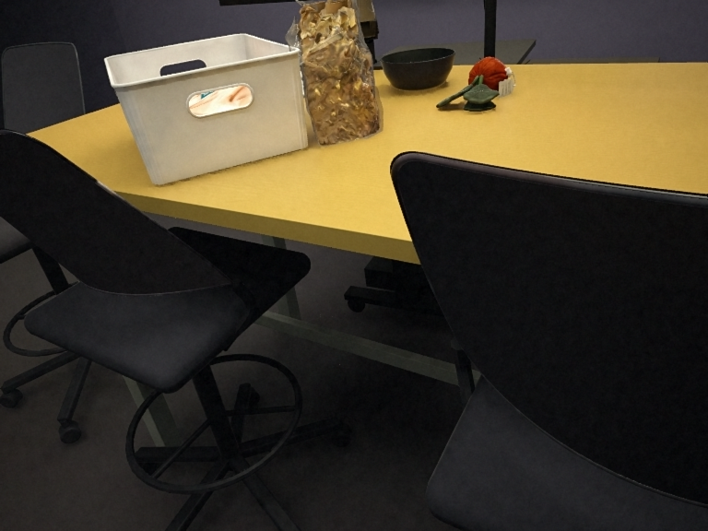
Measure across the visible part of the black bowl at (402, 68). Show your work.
True size ≈ 15.2 cm
Opposite edges: (384, 73), (452, 66)
Apparent size = √((452 − 384)² + (73 − 66)²) = 68 px
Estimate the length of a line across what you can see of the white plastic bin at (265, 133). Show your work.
True size ≈ 27.2 cm
Opposite edges: (127, 122), (302, 90)
Apparent size = √((302 − 127)² + (122 − 90)²) = 178 px
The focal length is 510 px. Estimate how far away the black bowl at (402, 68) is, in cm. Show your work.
Distance from the camera = focal length × true size / apparent size = 510 × 15.2 / 68 = 114.0 cm
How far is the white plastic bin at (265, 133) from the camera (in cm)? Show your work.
Distance from the camera = focal length × true size / apparent size = 510 × 27.2 / 178 = 77.9 cm
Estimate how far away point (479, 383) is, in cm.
74.0
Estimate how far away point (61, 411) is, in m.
1.692
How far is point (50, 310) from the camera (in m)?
1.076
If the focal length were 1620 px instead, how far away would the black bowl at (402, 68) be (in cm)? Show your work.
Distance from the camera = focal length × true size / apparent size = 1620 × 15.2 / 68 = 362.1 cm
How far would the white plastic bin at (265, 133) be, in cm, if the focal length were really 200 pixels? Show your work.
Distance from the camera = focal length × true size / apparent size = 200 × 27.2 / 178 = 30.6 cm
